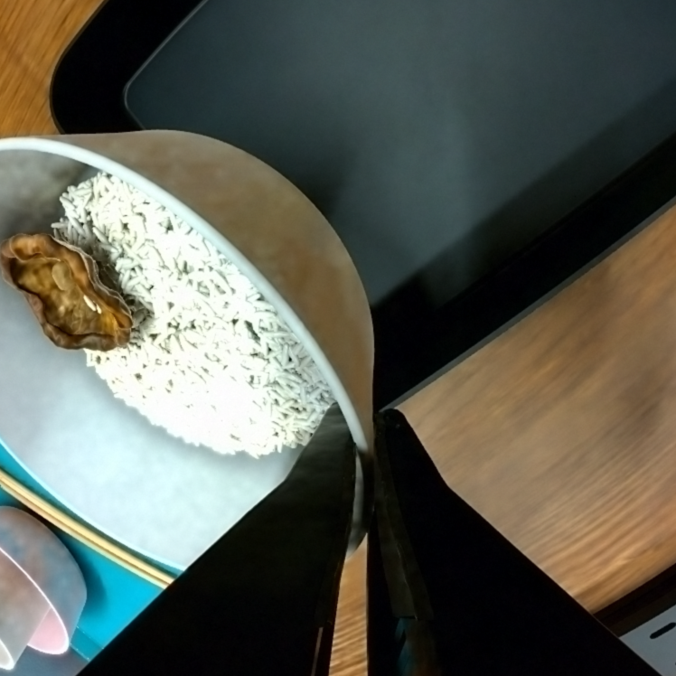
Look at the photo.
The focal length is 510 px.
[request] Say which is more distant from the camera: the brown wrinkled food scrap @ <67, 273> or the spot at pixel <272, 98>. Reply in plain English.
[reply] Probably the spot at pixel <272, 98>.
[request] Work out how far the wooden chopstick @ <50, 506> is from the camera's viewpoint. Reply in plain English.
[reply] It's 28.3cm away.
[request] Give the depth of the spot at pixel <580, 25> relative to the camera. Reply in plain English.
[reply] The spot at pixel <580, 25> sits about 15.2cm away.
[request] Let me know whether the pink bowl @ <69, 604> is farther from the camera than 50cm. Return a boolean.
[reply] False
[request] How far away does the spot at pixel <584, 62> sit from the point where this was shot? Reply in plain English.
[reply] The camera is 15.6cm from the spot at pixel <584, 62>.
[request] is the spot at pixel <580, 296> closer than 30cm to the camera
Return a boolean.
[reply] True
[request] Do you think the spot at pixel <585, 205> or the spot at pixel <175, 134> is closer to the camera? Reply in plain English.
[reply] I'd say the spot at pixel <175, 134>.
